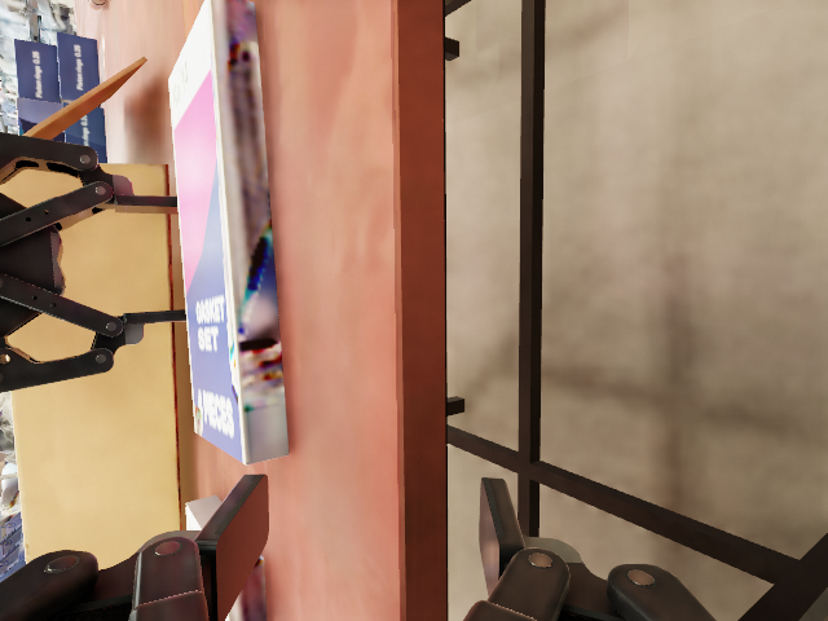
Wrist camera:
how far do I still have to push forward to be even with the surface at (x=241, y=18)
Use a full sentence.
Answer: The approach-axis offset between the TCP and the surface at (x=241, y=18) is 96 millimetres.
Tell me if the surface at (x=241, y=18) is further right than the fingers. Return a boolean.
Answer: False
How far does the arm still need to advance before the fingertips are even with the surface at (x=82, y=518)? Use a full sentence.
Answer: The forward distance from the fingertips along the gripper's pointing direction to the surface at (x=82, y=518) is 229 millimetres.
Q: how far are the fingertips from the surface at (x=414, y=75)? Use a full sentence.
Answer: The distance from the fingertips to the surface at (x=414, y=75) is 131 millimetres.
how far is the surface at (x=82, y=518) off the gripper centerline, left or right? Use a full sentence.
Answer: For the fingers to line up with the surface at (x=82, y=518), the hand should shift 262 millimetres left.
